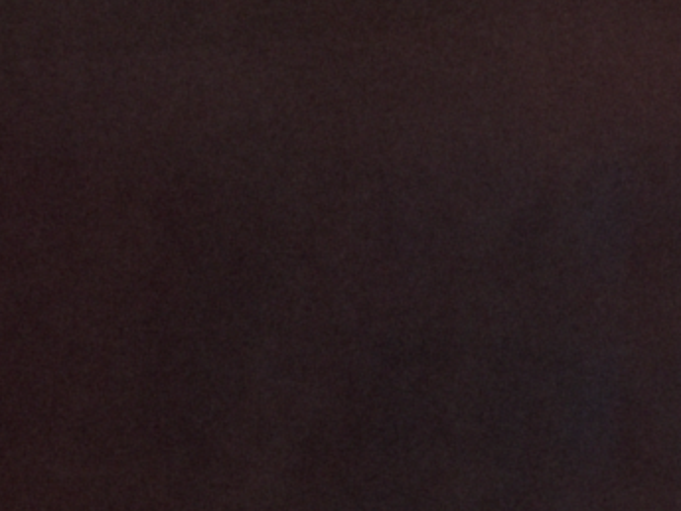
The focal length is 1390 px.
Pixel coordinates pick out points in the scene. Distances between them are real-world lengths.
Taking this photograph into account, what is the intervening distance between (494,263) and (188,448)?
39 mm

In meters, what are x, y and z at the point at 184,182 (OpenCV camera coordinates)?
(-0.015, -0.007, 0.133)

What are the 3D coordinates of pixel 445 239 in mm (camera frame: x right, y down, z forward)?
(11, -2, 146)

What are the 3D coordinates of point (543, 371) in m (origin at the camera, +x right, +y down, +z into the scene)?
(0.022, 0.013, 0.151)

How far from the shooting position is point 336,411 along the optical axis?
13.9cm

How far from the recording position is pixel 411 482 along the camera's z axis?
0.469 ft

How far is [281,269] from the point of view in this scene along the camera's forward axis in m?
0.137

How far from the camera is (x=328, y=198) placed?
0.460ft

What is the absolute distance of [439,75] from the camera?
147mm

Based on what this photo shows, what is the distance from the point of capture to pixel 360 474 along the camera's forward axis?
14.0cm

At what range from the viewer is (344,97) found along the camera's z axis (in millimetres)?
141

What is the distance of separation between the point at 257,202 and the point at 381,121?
0.054 ft

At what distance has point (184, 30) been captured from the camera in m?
0.134

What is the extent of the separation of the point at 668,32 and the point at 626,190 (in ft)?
0.064

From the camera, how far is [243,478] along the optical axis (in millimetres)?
134
